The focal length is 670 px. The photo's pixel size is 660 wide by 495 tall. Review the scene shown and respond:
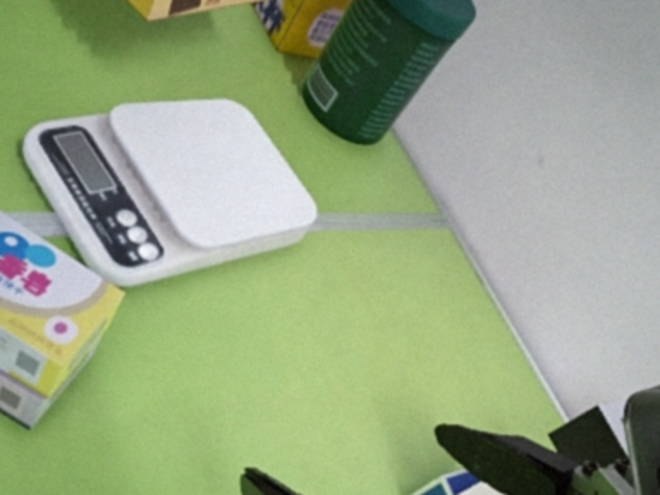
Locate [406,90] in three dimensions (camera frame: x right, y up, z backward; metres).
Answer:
(0.072, 0.147, -0.661)

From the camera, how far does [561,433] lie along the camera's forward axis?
37.2 centimetres

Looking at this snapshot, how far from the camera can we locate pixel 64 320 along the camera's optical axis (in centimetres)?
32.7

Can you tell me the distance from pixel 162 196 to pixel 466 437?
29.4 cm

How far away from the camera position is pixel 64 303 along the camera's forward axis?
33.3 cm

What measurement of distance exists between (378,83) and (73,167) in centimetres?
30.4

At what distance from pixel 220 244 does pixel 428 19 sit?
28.3 cm

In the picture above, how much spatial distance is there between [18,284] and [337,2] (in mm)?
496

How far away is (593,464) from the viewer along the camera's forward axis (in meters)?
0.22

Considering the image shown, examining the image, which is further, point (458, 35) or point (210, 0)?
point (458, 35)

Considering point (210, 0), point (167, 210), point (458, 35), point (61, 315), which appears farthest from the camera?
point (458, 35)

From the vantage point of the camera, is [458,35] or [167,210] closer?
[167,210]

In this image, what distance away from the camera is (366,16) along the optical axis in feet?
2.05

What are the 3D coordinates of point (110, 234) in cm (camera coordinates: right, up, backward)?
(-14.4, 0.7, -44.2)

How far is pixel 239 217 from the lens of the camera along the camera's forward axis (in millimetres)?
495

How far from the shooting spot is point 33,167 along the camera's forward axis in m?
0.46

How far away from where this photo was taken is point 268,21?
74.1 cm
